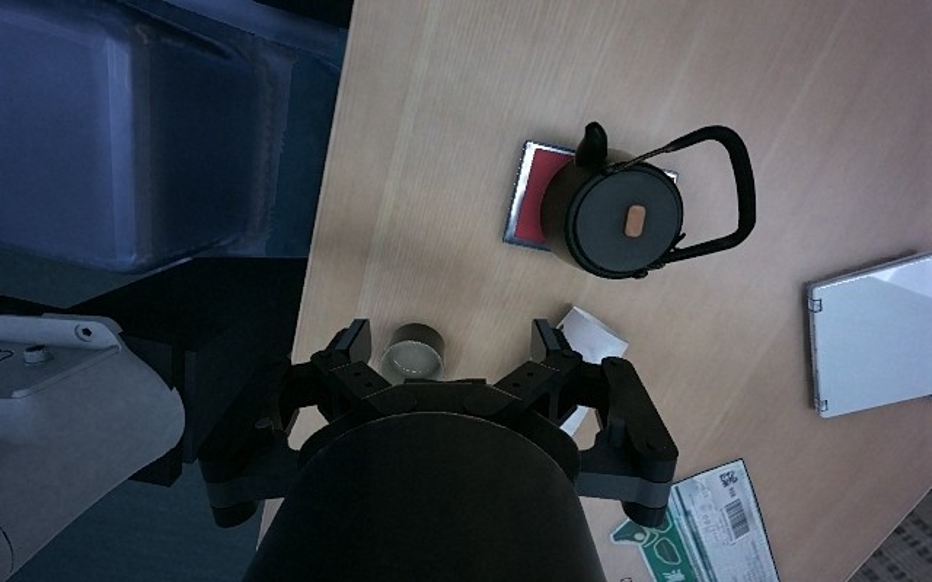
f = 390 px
fingertip plane to the red rectangular box at (543,159) (inches)	4.9
remaining stroke from the jaw tips to the black teapot at (558,216) (inches)	3.1
the red rectangular box at (543,159) L/R of the gripper	right
